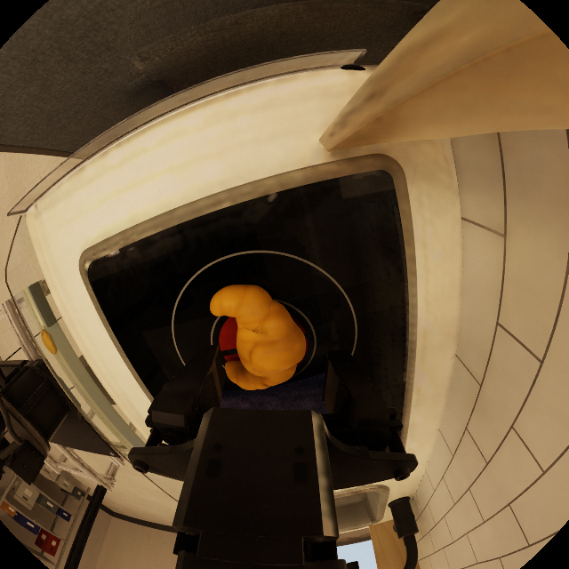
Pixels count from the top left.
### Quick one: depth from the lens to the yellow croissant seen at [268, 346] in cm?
11.2

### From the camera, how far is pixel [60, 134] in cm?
20.5

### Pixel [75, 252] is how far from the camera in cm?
12.0

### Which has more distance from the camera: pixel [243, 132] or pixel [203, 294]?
pixel [203, 294]

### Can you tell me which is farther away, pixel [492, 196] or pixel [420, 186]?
pixel [420, 186]

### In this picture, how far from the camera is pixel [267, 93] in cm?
9.5

